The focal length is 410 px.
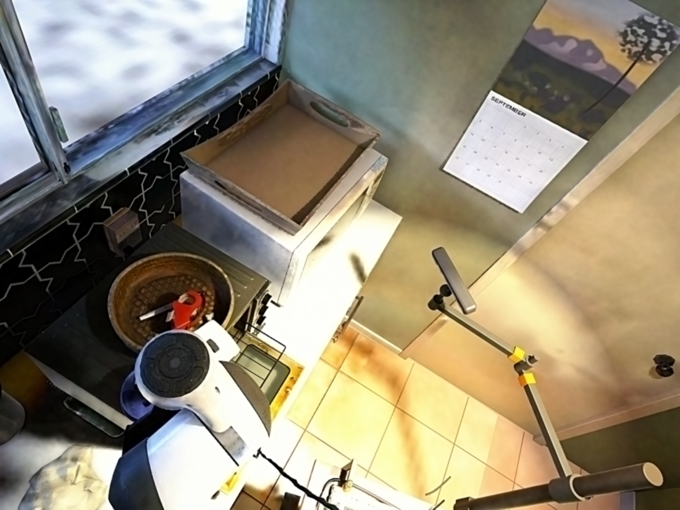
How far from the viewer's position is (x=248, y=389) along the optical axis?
48.1 cm

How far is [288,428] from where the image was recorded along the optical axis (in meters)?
1.97

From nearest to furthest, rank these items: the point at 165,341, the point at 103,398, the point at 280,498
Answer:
the point at 165,341, the point at 103,398, the point at 280,498

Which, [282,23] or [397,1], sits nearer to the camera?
[397,1]

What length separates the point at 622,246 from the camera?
1.32m

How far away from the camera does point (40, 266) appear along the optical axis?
0.92 m

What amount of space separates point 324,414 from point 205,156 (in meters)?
1.45

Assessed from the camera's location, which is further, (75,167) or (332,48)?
(332,48)

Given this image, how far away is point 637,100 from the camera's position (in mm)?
1033

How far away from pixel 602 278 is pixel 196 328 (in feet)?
4.42

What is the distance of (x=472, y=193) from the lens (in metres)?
1.43

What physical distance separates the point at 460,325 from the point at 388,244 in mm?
556

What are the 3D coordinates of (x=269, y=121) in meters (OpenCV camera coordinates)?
(-0.221, -0.417, 1.284)

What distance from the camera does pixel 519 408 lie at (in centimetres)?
218.9

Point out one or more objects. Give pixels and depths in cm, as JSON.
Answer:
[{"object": "brown wooden tray", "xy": [297, 154], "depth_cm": 123.4}, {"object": "red tape dispenser", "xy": [188, 313], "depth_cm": 85.5}]

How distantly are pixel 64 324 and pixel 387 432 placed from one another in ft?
5.46

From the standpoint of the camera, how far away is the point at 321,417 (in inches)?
80.23

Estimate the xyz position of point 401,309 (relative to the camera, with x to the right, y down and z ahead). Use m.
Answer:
(0.310, 0.275, 2.068)
